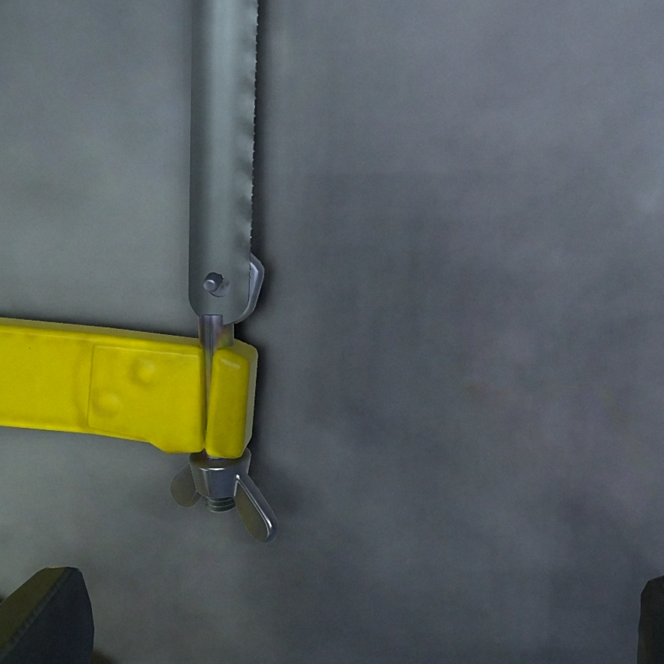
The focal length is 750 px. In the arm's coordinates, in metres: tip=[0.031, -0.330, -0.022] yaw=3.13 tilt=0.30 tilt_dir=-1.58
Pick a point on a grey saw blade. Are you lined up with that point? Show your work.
Grey saw blade: at (226, 133)
Going straight down, the gripper lands at: (369, 444)
Offset right in the image: about -0.023 m
Offset up in the image: about 0.059 m
Image right, in the arm's axes = (cos(yaw), sin(yaw)) = (cos(3.13), sin(3.13)) = (-1.000, 0.012)
Image up, in the arm's axes = (-sin(yaw), cos(yaw)) = (-0.012, -1.000)
Move = offset right * image right + offset up * image up = -0.023 * (-1.000, 0.012) + 0.059 * (-0.012, -1.000) = (0.022, -0.059) m
New position = tip + move = (0.031, -0.330) + (0.022, -0.059) = (0.053, -0.389) m
Distance to move = sqrt(0.022^2 + (-0.059)^2) = 0.063 m
Lined up (within 0.02 m)? 0.063 >= 0.02, so no
